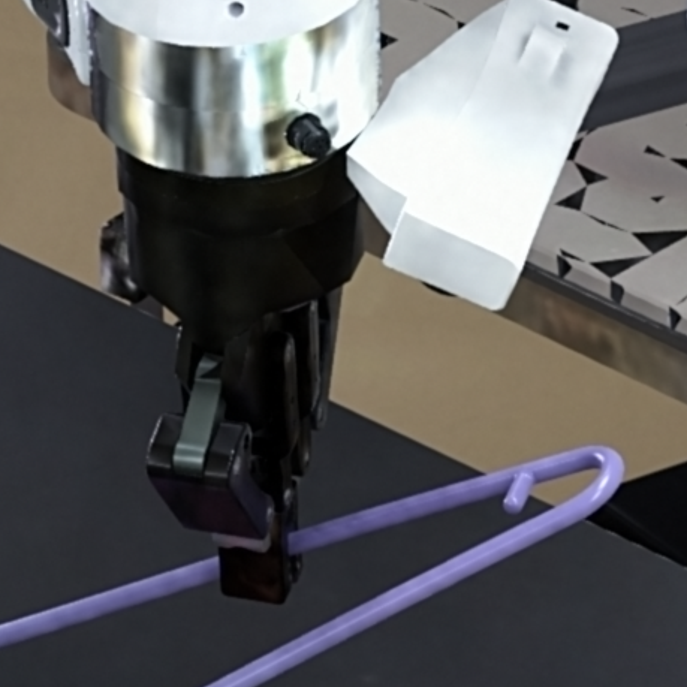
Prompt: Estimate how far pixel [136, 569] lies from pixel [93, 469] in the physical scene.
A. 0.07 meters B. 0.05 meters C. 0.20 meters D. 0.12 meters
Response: A.

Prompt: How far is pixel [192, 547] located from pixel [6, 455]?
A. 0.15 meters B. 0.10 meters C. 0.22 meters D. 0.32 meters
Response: B.

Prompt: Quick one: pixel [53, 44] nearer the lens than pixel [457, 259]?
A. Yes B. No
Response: B.

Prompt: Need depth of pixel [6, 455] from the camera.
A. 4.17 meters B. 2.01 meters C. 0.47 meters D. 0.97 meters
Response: B.

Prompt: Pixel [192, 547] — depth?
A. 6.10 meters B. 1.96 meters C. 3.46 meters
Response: B.

